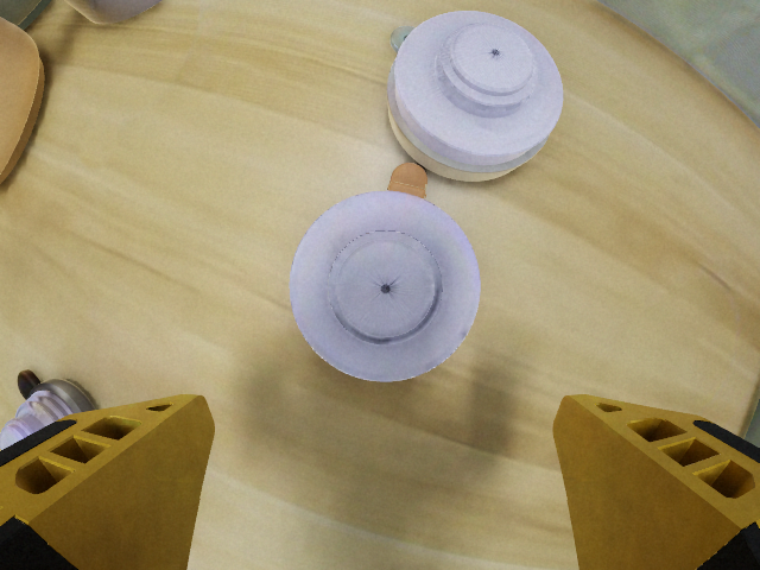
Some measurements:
**Question:** left or right of the gripper, the round lid near (468,90)? Answer in a sentence.
**Answer:** To bring the tool in line with the round lid near (468,90), nudge it right.

**Question:** Q: lateral offset of pixel (127,401) from the end effector's fingertips. Answer in a sentence.
**Answer:** The left-right offset of pixel (127,401) with respect to the end effector is 16.5 centimetres to the left.

**Question:** Along the gripper's forward direction, how far do the fingertips have left to the round lid near (468,90)? Answer in a sentence.
**Answer:** For the fingertips to be even with the round lid near (468,90), the arm must advance 9.4 centimetres.

**Question:** Looking at the fingertips, which is closer: pixel (181,214) or pixel (61,315)? Answer in a sentence.
**Answer:** Of pixel (181,214) and pixel (61,315), the one the claw is nearest to is pixel (181,214).

